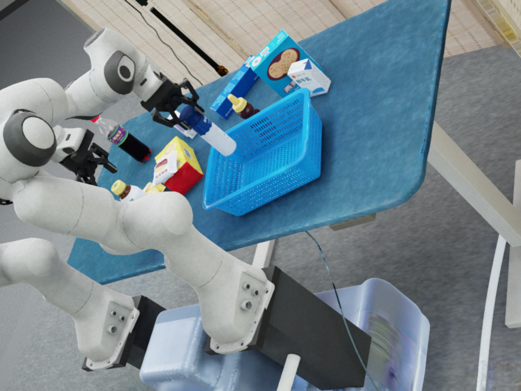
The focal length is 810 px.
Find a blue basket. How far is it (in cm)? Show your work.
Location: (309, 162)
Edge pixels: (204, 185), (322, 126)
Size in pixels = sqrt((322 - 204)^2 + (185 - 126)^2) = 132 px
Real size ≈ 34.8 cm
Depth = focal length * real size / size in pixels = 810 * 34.8 / 132 = 213.5 cm
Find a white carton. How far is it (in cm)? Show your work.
Location: (302, 78)
Edge pixels: (293, 62), (325, 93)
Size in pixels = sqrt((325 - 293)^2 + (93 - 62)^2) = 45 px
Real size ≈ 12.0 cm
Depth = focal length * real size / size in pixels = 810 * 12.0 / 45 = 216.0 cm
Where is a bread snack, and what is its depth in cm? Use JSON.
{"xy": [164, 172], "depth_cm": 234.5}
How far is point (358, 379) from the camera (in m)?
2.064
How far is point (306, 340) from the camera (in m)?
1.950
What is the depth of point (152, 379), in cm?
203.5
